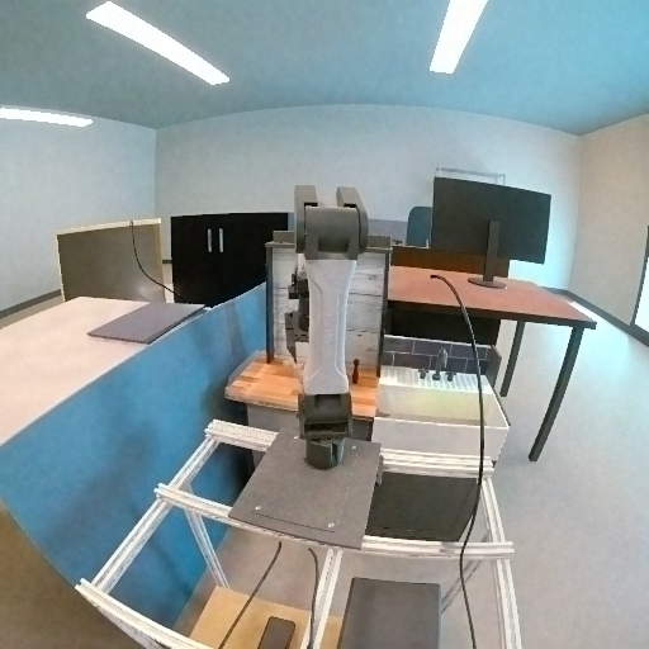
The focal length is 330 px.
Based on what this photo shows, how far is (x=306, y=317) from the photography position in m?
0.734

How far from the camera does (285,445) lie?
553 millimetres

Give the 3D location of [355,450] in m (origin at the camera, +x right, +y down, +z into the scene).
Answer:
(0.053, 0.217, 0.539)

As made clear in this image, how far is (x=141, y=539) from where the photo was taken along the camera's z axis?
357 mm

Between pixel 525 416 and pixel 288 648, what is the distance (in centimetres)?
166.8

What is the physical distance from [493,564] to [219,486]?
0.812 m

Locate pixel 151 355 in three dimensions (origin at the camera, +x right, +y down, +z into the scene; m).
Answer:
(-0.376, 0.067, 0.649)

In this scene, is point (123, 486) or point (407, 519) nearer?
point (123, 486)

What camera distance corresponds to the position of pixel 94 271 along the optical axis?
1.623 meters

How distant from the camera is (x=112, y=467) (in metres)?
0.505

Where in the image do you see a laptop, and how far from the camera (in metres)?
(137, 321), 0.813 metres

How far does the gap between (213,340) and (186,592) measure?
0.766 metres

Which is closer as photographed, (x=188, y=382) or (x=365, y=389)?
(x=188, y=382)

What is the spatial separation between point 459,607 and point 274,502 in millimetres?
780

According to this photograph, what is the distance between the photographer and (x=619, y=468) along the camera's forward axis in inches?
42.06

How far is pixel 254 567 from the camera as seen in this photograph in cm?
82.3

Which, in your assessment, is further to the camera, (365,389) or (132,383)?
(365,389)

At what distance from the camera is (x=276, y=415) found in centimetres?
83.4
